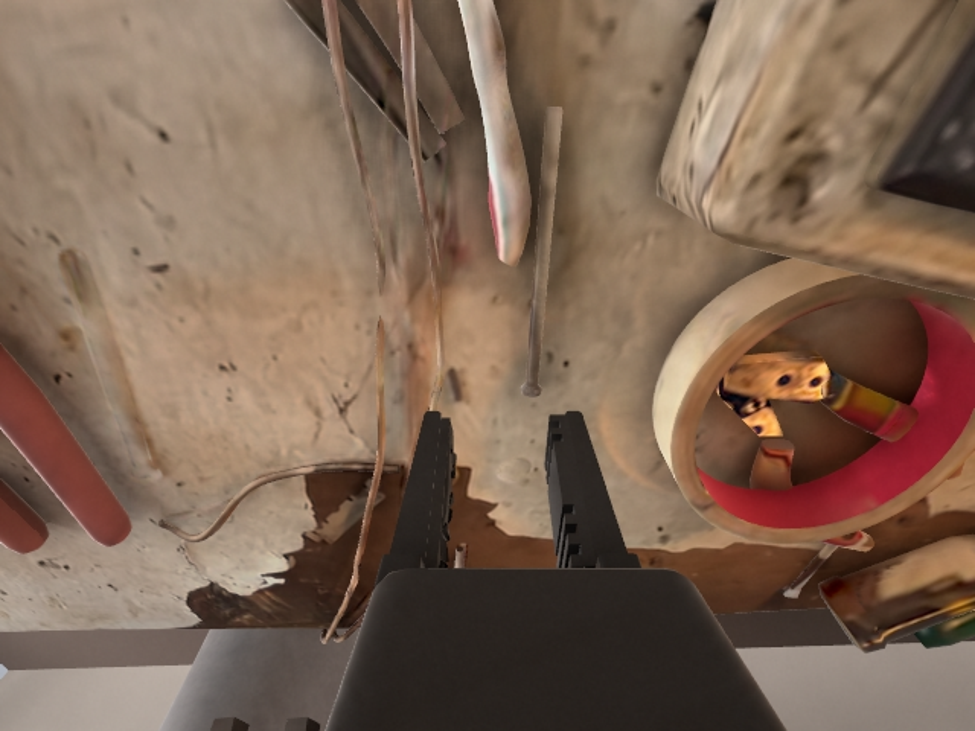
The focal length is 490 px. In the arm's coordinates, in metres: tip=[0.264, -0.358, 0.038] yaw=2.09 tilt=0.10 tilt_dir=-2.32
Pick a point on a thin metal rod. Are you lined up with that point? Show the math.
Thin metal rod: at (533, 378)
Going straight down, the gripper lands at: (503, 338)
Offset right in the picture ≈ 0.011 m
Offset up in the picture ≈ -0.011 m
Picture right, in the arm's axes = (cos(yaw), sin(yaw)) = (cos(2.09), sin(2.09)) = (-0.496, 0.868)
Picture up, in the arm's axes = (-sin(yaw), cos(yaw)) = (-0.868, -0.496)
Move = offset right × picture right + offset up × picture up = 0.011 × (-0.496, 0.868) + (-0.011) × (-0.868, -0.496) = (0.004, 0.015) m
Goal = tip + move = (0.264, -0.358) + (0.004, 0.015) = (0.268, -0.343) m
Distance to move = √(0.004² + 0.015²) = 0.016 m
Lined up (within 0.02 m)? 0.016 < 0.02, so yes
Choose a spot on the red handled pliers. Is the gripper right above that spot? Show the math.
Red handled pliers: at (75, 469)
Going straight down, the gripper lands at: (503, 338)
Offset right in the picture ≈ -0.150 m
Offset up in the picture ≈ -0.048 m
Picture right, in the arm's axes = (cos(yaw), sin(yaw)) = (cos(2.09), sin(2.09)) = (-0.496, 0.868)
Picture up, in the arm's axes = (-sin(yaw), cos(yaw)) = (-0.868, -0.496)
Move = offset right × picture right + offset up × picture up = -0.150 × (-0.496, 0.868) + (-0.048) × (-0.868, -0.496) = (0.116, -0.106) m
Goal = tip + move = (0.264, -0.358) + (0.116, -0.106) = (0.380, -0.464) m
Distance to move = √(0.116² + (-0.106)²) = 0.157 m
Lined up (within 0.02 m)? 0.157 ≥ 0.02, so no
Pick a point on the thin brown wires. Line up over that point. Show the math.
Thin brown wires: at (407, 70)
Going straight down, the gripper lands at: (503, 338)
Offset right in the picture ≈ -0.021 m
Offset up in the picture ≈ 0.073 m
Picture right, in the arm's axes = (cos(yaw), sin(yaw)) = (cos(2.09), sin(2.09)) = (-0.496, 0.868)
Picture up, in the arm's axes = (-sin(yaw), cos(yaw)) = (-0.868, -0.496)
Move = offset right × picture right + offset up × picture up = -0.021 × (-0.496, 0.868) + 0.073 × (-0.868, -0.496) = (-0.053, -0.054) m
Goal = tip + move = (0.264, -0.358) + (-0.053, -0.054) = (0.211, -0.412) m
Distance to move = √((-0.053)² + (-0.054)²) = 0.076 m
Already lined up (within 0.02 m)? 0.076 ≥ 0.02, so no
